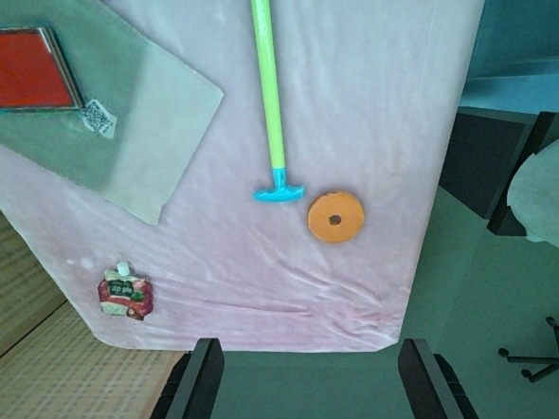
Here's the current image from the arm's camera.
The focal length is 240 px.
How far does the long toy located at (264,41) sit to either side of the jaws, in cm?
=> Left 4 centimeters.
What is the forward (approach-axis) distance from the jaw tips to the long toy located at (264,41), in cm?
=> Roughly 26 centimeters.
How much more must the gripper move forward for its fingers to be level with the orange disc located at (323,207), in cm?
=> Roughly 26 centimeters.
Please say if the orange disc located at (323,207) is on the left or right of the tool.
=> Right.
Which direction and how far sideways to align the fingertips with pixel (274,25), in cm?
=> Left 4 centimeters.
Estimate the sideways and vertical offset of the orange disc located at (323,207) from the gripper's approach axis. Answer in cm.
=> Right 3 centimeters / down 6 centimeters.
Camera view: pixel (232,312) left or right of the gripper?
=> Left.
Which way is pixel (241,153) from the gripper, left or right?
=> Left.
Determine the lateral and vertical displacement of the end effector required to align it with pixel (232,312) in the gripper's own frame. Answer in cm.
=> Left 15 centimeters / down 32 centimeters.
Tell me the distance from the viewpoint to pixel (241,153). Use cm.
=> Roughly 34 centimeters.
